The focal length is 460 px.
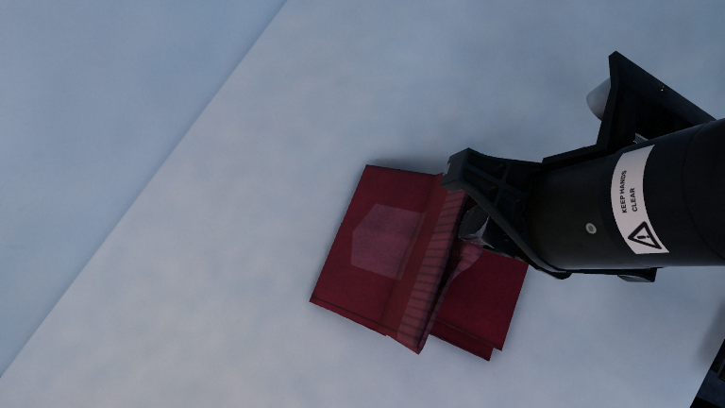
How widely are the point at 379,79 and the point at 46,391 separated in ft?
1.676

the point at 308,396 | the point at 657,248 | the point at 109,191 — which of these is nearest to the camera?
the point at 657,248

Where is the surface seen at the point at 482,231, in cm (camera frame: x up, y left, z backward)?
(-1.7, -7.2, -27.7)

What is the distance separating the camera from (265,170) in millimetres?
537

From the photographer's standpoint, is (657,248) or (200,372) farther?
(200,372)

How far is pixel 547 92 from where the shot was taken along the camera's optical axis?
48.2 centimetres

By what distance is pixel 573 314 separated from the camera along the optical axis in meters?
0.407

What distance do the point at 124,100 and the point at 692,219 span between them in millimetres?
513

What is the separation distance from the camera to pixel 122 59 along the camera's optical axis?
1.552ft

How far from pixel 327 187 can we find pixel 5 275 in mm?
347

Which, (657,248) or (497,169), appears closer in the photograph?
(657,248)

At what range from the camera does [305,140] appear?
0.537 metres

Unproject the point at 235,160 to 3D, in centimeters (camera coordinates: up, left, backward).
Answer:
(5.2, 15.2, -55.2)

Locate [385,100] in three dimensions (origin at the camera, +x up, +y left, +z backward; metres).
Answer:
(0.118, -0.026, -0.527)

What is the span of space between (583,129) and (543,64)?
87mm

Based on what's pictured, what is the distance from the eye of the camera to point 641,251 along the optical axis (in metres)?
0.196

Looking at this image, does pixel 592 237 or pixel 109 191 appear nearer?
pixel 592 237

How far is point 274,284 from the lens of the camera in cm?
48.7

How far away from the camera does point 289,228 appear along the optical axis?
504 mm

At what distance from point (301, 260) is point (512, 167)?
0.930 feet

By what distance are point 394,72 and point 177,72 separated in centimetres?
25.0

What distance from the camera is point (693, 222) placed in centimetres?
16.9

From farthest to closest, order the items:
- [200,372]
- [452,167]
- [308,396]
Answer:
[200,372]
[308,396]
[452,167]
